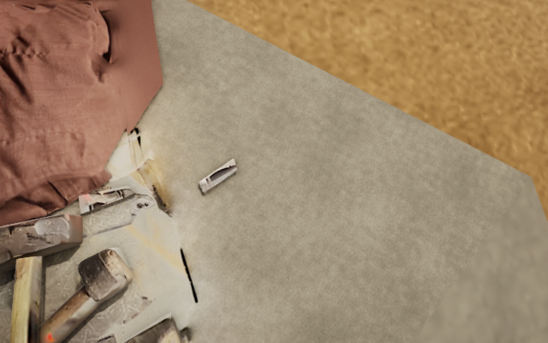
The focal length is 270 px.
camera range to the spot at pixel (71, 312) - 47 cm.
camera range to the hammer at pixel (21, 238) - 47 cm.
the spot at pixel (145, 57) ↔ the hammer at pixel (21, 238) distance - 43 cm.
foreground pick, the spot at pixel (98, 117) vs the spot at pixel (33, 300) - The spot at pixel (33, 300).
camera range to the spot at pixel (24, 213) - 52 cm.
